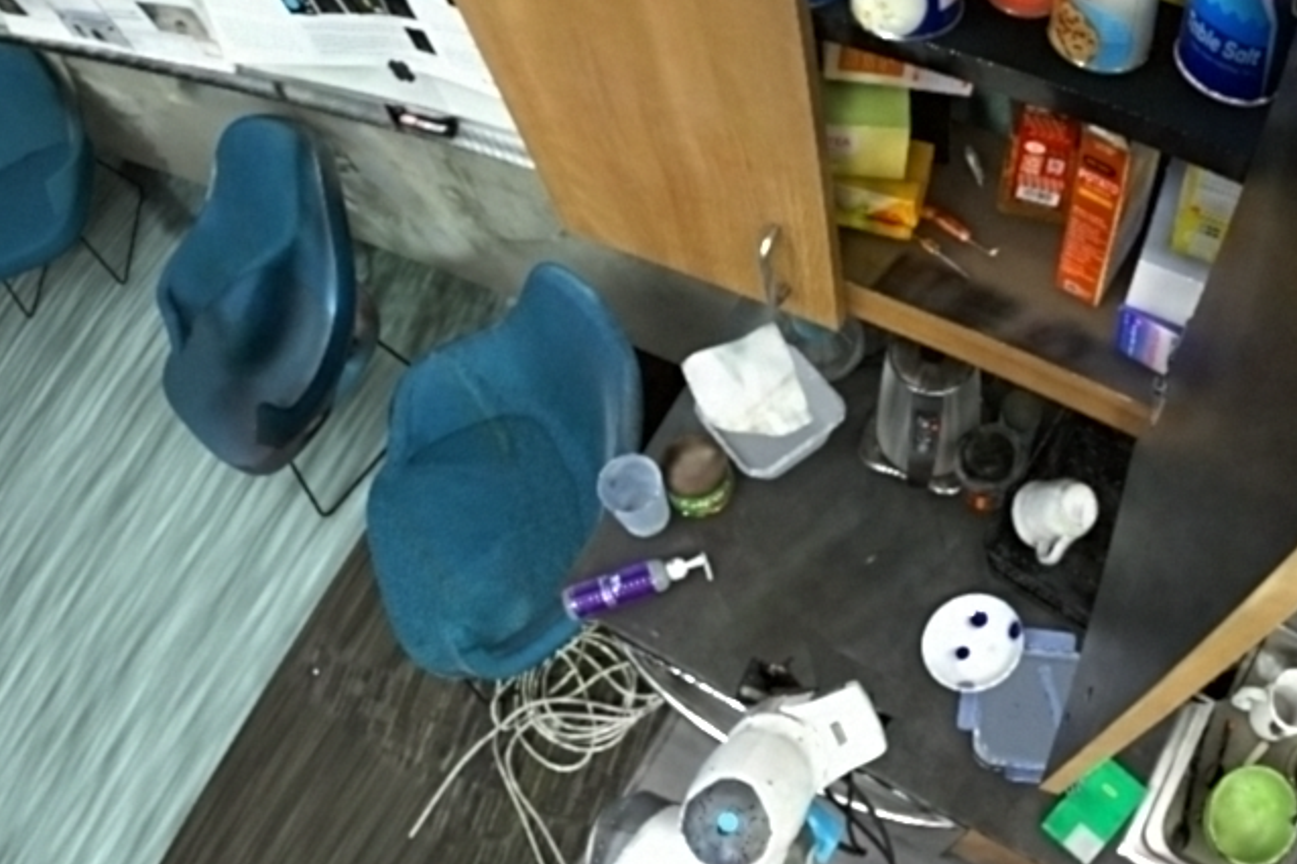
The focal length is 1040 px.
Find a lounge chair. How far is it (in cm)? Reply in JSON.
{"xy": [497, 452], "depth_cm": 217.4}
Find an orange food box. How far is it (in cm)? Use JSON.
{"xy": [1106, 198], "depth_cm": 75.2}
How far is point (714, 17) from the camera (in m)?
0.68
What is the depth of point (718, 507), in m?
1.52
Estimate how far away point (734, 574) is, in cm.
148.7
